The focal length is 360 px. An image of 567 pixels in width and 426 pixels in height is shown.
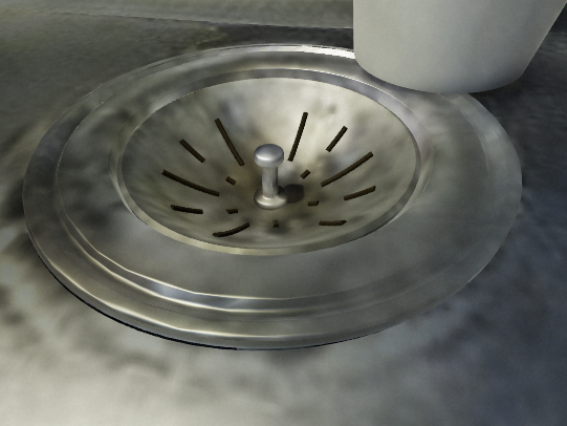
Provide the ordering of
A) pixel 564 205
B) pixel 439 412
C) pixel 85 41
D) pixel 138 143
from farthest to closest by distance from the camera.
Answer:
pixel 85 41, pixel 138 143, pixel 564 205, pixel 439 412

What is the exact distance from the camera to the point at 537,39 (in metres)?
0.103

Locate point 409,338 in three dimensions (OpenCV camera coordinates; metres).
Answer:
(0.019, 0.019, 0.056)

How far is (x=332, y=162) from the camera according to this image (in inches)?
4.75

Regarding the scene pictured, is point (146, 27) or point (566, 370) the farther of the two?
point (146, 27)

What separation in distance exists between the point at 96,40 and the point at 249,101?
0.240ft

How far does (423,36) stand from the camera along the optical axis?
100mm

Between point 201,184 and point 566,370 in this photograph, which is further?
point 201,184

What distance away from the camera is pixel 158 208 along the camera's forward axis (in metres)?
0.090

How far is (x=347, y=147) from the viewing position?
120 mm

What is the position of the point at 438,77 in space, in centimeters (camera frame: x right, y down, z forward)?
(4.6, -4.1, 10.8)

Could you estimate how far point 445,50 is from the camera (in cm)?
10.1

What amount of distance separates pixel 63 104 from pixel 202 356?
0.319 feet

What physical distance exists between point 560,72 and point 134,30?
16.1 cm

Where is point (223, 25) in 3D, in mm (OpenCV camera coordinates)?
(-26, -82, 155)

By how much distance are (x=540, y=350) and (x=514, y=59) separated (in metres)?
0.087

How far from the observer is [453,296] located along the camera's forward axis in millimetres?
61

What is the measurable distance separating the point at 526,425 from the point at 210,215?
0.081m

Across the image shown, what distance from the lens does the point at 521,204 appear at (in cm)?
7.7

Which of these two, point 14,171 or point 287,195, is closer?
point 14,171

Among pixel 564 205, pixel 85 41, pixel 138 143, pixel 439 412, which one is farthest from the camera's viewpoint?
pixel 85 41

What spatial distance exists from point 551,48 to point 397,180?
0.091 m

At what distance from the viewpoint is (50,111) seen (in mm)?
107
